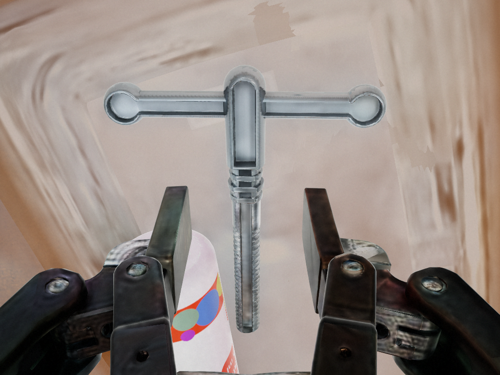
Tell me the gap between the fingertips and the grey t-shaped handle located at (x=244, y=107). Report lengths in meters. 0.052 meters
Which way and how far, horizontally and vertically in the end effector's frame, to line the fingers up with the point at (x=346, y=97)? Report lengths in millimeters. right by 41 millimeters / up by 24 millimeters
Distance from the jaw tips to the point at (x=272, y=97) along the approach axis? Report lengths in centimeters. 4.6 centimeters
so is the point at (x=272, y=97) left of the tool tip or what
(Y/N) N
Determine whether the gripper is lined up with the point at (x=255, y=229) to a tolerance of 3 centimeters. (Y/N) N
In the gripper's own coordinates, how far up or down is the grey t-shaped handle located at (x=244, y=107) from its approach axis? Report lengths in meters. up by 0.019 meters
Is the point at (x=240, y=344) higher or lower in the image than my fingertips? lower
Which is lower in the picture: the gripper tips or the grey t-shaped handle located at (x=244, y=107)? the gripper tips
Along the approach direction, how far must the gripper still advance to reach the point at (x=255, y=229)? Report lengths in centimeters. 4.5 centimeters
